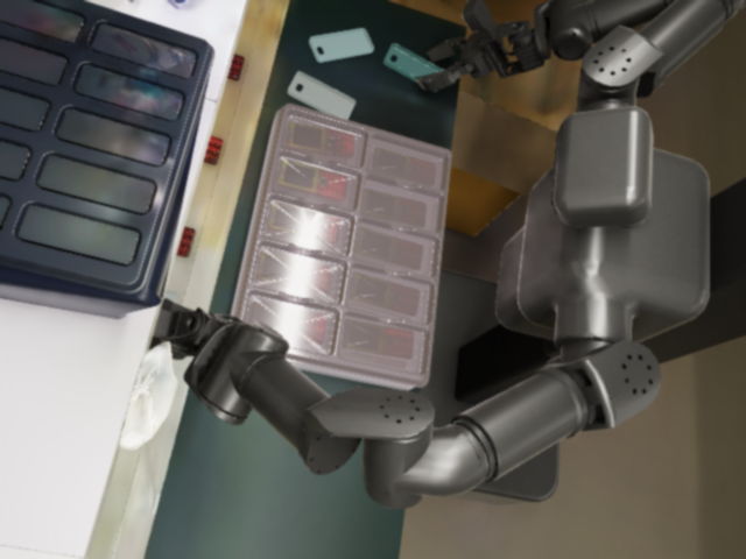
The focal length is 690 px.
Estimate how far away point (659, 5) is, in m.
1.22
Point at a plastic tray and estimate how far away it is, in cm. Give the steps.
Location: (337, 193)
Edges: (254, 224), (440, 265)
Size in pixels = √((440 - 254)² + (265 - 224)²) = 190 px
Real size ≈ 35.6 cm
Distance = focal length · real size / size in pixels = 690 · 35.6 / 190 = 129.3 cm
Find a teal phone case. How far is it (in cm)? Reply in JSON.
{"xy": [408, 58], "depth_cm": 154.9}
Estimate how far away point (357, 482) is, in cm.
120.4
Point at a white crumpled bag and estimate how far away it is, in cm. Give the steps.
Location: (150, 404)
Edges: (136, 448), (169, 341)
Size in pixels = √((169 - 136)² + (448 - 341)²) = 112 px
Real size ≈ 12.4 cm
Distance = focal length · real size / size in pixels = 690 · 12.4 / 112 = 76.4 cm
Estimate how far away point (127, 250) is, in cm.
71.5
